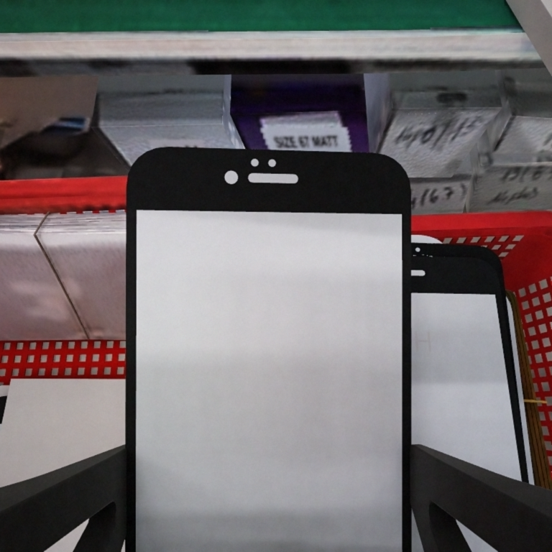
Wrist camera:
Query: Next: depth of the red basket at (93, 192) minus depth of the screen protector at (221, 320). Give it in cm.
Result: Estimated 9.7cm.
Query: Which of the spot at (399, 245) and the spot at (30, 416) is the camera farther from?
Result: Looks like the spot at (30, 416).
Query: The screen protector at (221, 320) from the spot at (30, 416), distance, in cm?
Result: Straight line: 20.1cm.
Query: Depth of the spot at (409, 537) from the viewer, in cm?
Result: About 10.8cm.
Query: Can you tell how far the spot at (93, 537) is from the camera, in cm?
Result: It's 9.1cm away.
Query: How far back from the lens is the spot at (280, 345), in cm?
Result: About 10.5cm.
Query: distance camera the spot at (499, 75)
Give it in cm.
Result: About 26.0cm.
